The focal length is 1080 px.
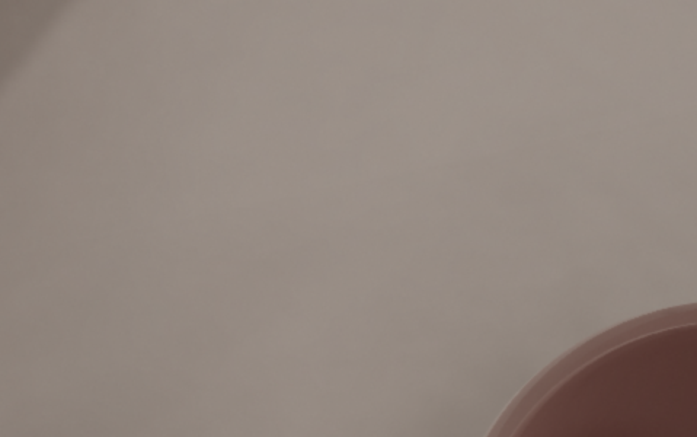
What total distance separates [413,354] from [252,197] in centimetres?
5.6

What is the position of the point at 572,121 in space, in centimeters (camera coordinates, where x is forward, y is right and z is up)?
(25.7, 5.4, 2.3)

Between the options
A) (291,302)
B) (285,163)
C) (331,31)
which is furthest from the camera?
(331,31)

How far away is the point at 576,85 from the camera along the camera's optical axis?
10.41 inches

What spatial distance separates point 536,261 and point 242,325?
65 millimetres

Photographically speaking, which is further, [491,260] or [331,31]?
[331,31]

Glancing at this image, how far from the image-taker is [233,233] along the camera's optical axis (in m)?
0.244

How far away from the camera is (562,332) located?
224 mm

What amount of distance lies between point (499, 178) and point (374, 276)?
39 millimetres

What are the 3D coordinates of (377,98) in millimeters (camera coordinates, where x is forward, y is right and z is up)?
(266, 7, 30)

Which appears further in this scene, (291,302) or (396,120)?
(396,120)

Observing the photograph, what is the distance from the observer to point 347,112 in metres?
0.263

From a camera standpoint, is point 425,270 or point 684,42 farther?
point 684,42

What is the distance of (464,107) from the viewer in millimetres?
262

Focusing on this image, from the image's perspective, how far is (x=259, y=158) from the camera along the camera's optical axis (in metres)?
0.257

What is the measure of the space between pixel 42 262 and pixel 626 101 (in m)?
0.142

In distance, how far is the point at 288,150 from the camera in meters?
0.257

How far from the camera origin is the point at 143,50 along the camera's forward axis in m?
0.280

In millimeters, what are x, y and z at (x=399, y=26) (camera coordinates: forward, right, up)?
(280, 13, 50)

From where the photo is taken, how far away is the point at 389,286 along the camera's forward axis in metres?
0.233

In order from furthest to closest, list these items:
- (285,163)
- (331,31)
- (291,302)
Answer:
1. (331,31)
2. (285,163)
3. (291,302)

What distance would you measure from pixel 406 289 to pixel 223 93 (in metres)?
0.074

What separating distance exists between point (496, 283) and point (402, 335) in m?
0.024
